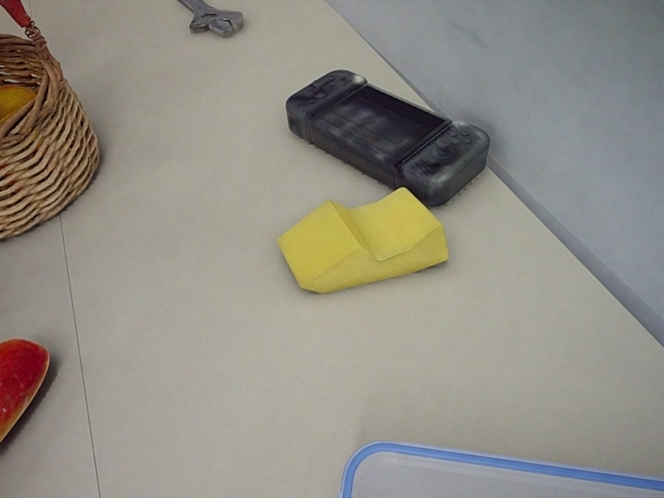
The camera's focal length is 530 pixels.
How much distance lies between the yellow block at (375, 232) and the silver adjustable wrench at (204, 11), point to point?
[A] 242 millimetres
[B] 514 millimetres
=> [B]
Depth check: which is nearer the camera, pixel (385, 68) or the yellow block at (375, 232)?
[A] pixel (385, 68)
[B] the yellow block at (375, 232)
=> [B]
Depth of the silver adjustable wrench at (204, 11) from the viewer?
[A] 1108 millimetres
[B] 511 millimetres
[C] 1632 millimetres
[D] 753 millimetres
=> [D]
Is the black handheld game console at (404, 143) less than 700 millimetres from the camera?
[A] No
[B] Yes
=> [B]
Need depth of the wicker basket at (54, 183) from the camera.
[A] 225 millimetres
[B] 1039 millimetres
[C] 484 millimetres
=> [C]
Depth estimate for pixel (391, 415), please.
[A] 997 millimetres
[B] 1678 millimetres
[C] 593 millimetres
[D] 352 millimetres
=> [D]
